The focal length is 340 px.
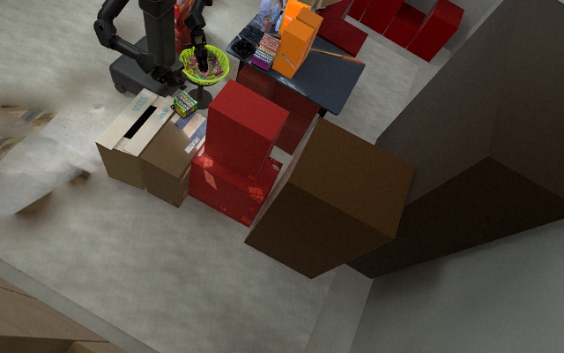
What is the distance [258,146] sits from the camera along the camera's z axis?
1805 millimetres

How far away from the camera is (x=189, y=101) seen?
2183 millimetres

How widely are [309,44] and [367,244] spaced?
4.399 ft

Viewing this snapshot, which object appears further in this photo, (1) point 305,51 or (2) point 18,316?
(1) point 305,51

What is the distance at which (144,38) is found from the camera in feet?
9.05

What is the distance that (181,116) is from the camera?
2.20m

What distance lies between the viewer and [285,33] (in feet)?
6.70

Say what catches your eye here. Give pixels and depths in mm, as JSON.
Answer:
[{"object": "yellow-green plastic basket", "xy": [181, 56], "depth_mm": 2478}, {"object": "brown cardboard box", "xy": [165, 177], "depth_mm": 2100}, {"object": "tall brown carton", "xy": [338, 181], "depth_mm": 1617}, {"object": "empty black tray", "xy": [247, 42], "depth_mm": 2311}, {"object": "orange product box", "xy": [310, 18], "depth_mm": 2131}]

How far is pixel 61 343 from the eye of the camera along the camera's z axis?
48.95 inches

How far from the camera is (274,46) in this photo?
2.30 meters

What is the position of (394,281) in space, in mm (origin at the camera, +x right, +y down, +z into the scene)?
(765, 717, 2305)

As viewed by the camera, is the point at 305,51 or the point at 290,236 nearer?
the point at 290,236

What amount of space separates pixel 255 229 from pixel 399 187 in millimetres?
955

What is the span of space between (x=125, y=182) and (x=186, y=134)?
0.67 meters

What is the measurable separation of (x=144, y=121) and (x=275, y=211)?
1.11 m

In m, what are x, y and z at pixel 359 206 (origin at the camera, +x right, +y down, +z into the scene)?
(0.362, 0.139, 1.589)

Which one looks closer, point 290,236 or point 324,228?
point 324,228

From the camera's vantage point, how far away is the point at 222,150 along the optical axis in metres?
1.99
